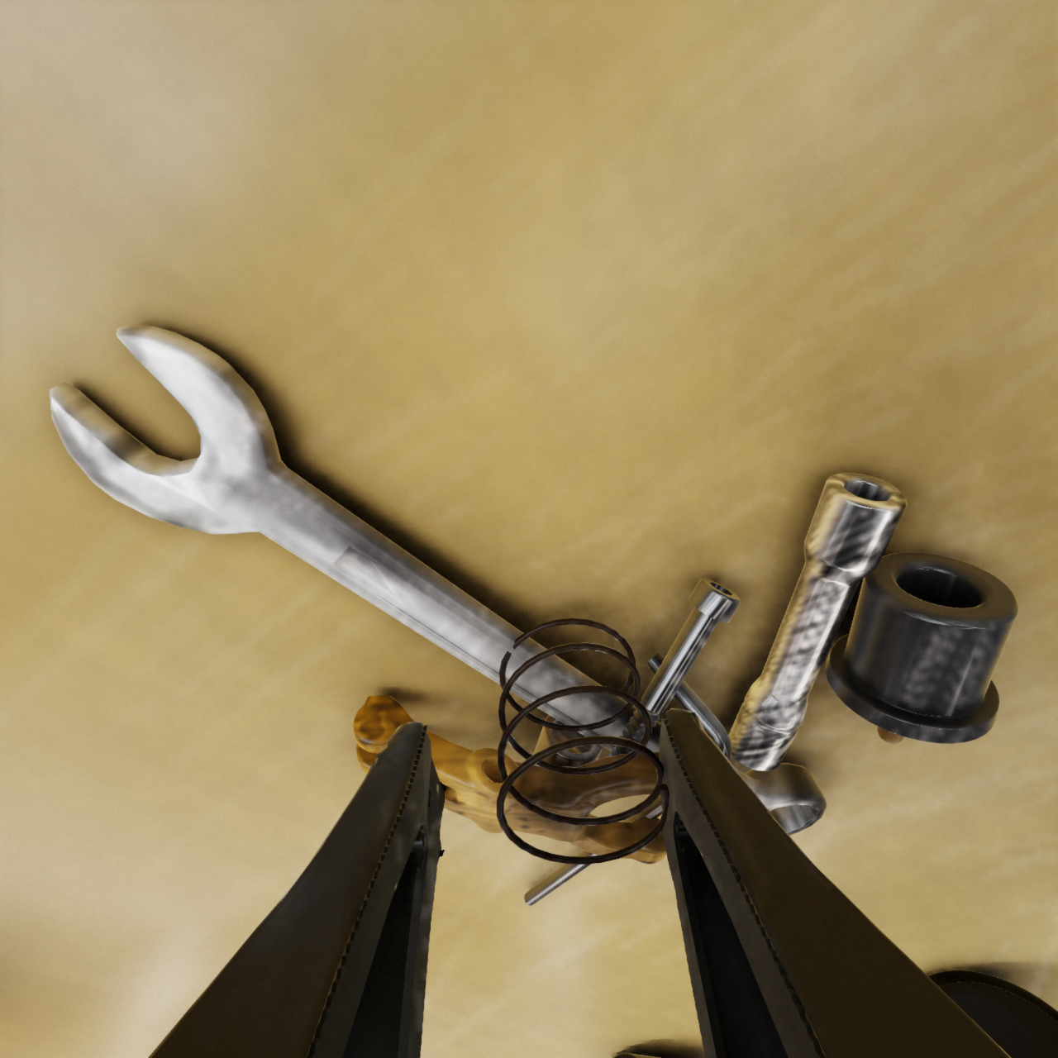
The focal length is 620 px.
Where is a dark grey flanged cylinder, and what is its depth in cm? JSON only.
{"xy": [900, 682], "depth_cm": 10.6}
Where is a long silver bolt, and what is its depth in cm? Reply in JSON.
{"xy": [698, 626], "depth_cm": 11.5}
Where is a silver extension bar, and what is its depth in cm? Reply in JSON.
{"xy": [812, 610], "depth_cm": 11.2}
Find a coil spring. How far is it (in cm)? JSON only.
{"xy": [525, 764], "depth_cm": 9.0}
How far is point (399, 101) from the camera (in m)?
0.077
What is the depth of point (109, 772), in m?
0.149
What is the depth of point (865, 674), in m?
0.112
